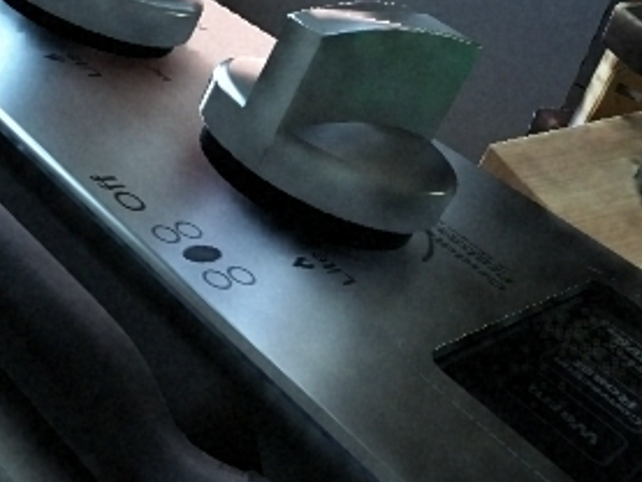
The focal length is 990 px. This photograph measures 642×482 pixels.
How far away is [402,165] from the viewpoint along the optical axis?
0.180 m

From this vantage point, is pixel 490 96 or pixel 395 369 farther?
pixel 490 96

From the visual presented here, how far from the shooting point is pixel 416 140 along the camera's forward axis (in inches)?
7.73

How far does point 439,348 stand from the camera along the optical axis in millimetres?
164

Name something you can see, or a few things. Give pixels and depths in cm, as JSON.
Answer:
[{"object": "range knob", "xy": [378, 177], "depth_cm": 17.2}]

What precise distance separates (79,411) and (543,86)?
4.077 ft

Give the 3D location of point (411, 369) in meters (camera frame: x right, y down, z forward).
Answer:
(0.013, 0.019, 0.153)

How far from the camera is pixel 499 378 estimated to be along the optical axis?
0.173m

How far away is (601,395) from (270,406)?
76 mm

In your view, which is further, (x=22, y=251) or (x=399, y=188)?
(x=399, y=188)

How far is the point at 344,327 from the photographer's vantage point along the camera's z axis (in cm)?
15.4

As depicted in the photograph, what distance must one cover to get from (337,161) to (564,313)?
6.8 cm

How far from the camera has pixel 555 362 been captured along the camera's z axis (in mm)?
189

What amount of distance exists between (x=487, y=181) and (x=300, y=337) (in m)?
0.119

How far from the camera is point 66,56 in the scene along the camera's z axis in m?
0.195

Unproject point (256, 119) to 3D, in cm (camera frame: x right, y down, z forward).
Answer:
(-1.1, -2.1, 17.0)

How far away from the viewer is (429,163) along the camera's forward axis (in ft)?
0.620

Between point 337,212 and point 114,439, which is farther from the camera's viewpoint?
point 337,212
